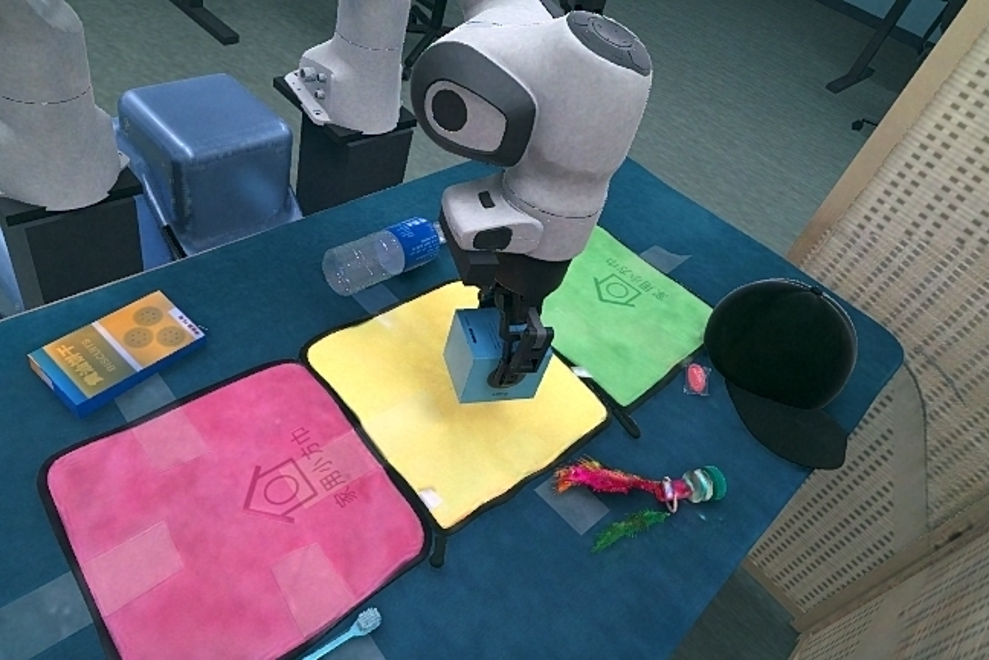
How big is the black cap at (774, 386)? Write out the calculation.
Physical size ≈ 22.7 cm
Endpoints: (768, 449), (787, 279)
Size in pixels = √((787 - 768)² + (449 - 279)²) = 171 px
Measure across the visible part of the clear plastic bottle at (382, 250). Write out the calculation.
Physical size ≈ 6.1 cm
Endpoints: (375, 232), (392, 276)
Size in pixels = √((392 - 375)² + (276 - 232)²) = 47 px
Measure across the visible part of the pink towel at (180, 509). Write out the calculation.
Physical size ≈ 34.4 cm
Endpoints: (44, 509), (420, 509)
Size in pixels = 420 - 44 = 376 px
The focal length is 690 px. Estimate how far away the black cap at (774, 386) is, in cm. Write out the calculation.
Distance from the camera = focal length × physical size / size in pixels = 690 × 22.7 / 171 = 91.6 cm
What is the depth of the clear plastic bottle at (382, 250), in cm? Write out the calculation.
Distance from the camera = focal length × physical size / size in pixels = 690 × 6.1 / 47 = 89.6 cm
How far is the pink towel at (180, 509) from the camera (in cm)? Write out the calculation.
Distance from the camera = focal length × physical size / size in pixels = 690 × 34.4 / 376 = 63.1 cm
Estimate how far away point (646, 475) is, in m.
0.802
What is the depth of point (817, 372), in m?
0.878
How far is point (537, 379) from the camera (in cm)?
71.9
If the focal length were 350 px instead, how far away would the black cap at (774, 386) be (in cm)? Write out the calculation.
Distance from the camera = focal length × physical size / size in pixels = 350 × 22.7 / 171 = 46.5 cm
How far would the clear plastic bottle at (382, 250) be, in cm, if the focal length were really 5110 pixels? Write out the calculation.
Distance from the camera = focal length × physical size / size in pixels = 5110 × 6.1 / 47 = 663.2 cm
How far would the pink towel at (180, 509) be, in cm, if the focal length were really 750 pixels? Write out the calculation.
Distance from the camera = focal length × physical size / size in pixels = 750 × 34.4 / 376 = 68.6 cm
